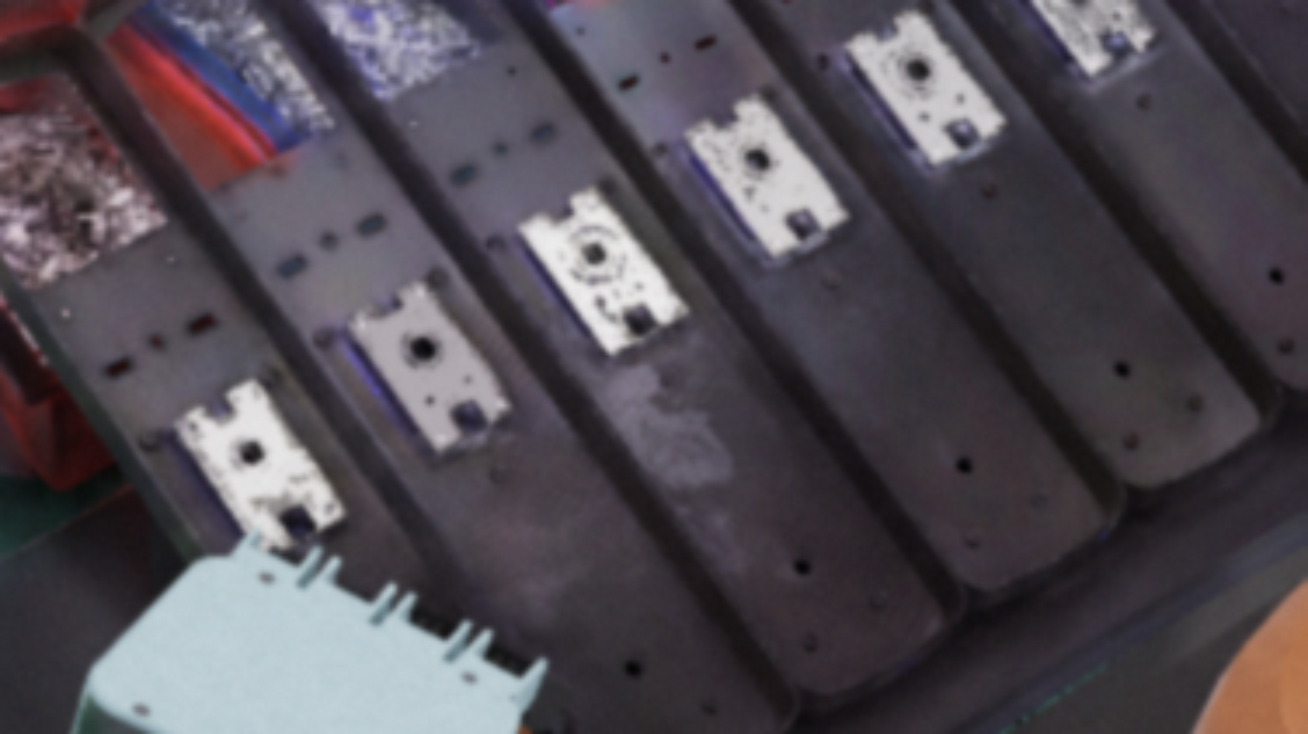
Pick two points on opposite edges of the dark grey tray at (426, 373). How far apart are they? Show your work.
Actual size ≈ 6.7 cm
Edge pixels: (361, 419), (521, 307)
Size in the image = √((521 − 361)² + (419 − 307)²) = 195 px
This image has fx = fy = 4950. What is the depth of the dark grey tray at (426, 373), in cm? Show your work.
Distance = focal length × actual size ÷ size in the image = 4950 × 6.7 ÷ 195 = 170.1 cm
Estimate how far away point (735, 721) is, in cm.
164.3
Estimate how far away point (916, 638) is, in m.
1.67
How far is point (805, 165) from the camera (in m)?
1.72
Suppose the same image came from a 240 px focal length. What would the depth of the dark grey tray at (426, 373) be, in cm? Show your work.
Distance = focal length × actual size ÷ size in the image = 240 × 6.7 ÷ 195 = 8.2 cm
